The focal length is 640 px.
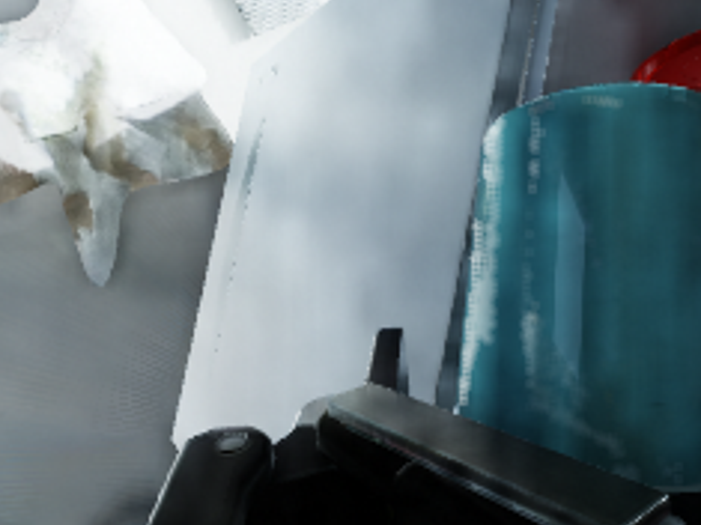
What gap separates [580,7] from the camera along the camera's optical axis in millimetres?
178

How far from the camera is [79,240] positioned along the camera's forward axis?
0.444 m

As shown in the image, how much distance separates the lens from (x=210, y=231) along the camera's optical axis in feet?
1.651

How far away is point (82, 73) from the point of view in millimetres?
407

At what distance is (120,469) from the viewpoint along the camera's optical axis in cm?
48.2

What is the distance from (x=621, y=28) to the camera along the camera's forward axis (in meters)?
0.185

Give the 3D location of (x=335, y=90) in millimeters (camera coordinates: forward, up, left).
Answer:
(287, 74, 2)

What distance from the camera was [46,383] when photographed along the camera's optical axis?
18.25 inches

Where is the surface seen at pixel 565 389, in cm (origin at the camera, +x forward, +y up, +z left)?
(11.2, -2.4, -4.1)

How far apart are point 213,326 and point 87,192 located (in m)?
0.118

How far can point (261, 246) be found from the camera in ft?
1.118
